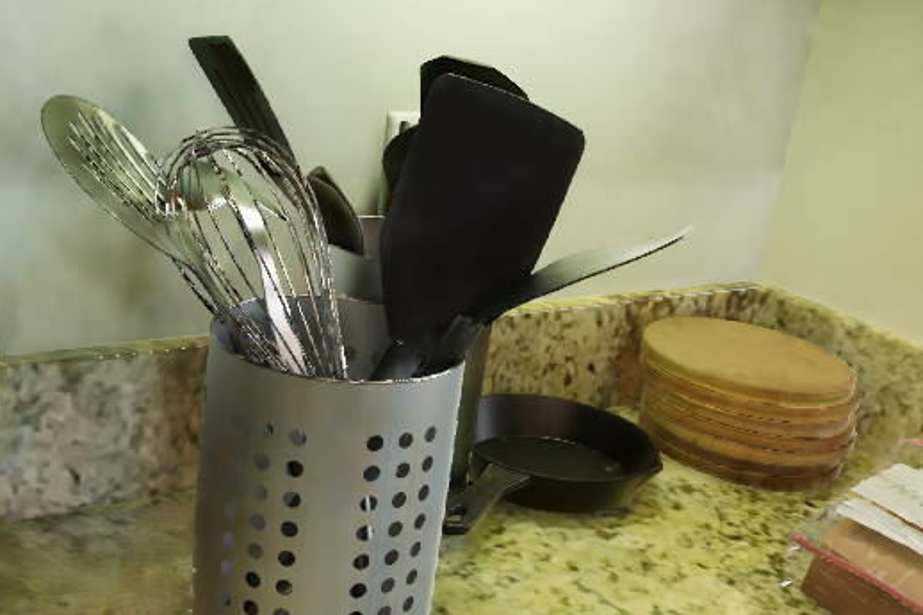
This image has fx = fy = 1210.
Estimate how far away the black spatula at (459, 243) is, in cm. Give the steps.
Actual size ≈ 7.4 cm
Opposite edges: (386, 217), (532, 270)
Size in pixels = √((532 - 386)² + (270 - 217)²) = 155 px
Depth = focal length · actual size / size in pixels = 1210 · 7.4 / 155 = 57.8 cm
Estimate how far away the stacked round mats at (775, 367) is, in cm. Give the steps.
Actual size ≈ 17.5 cm
Opposite edges: (641, 338), (855, 385)
Size in pixels = √((855 - 641)² + (385 - 338)²) = 219 px
Depth = focal length · actual size / size in pixels = 1210 · 17.5 / 219 = 96.7 cm
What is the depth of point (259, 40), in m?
0.729
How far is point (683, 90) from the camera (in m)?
1.001
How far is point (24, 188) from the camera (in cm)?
66.6
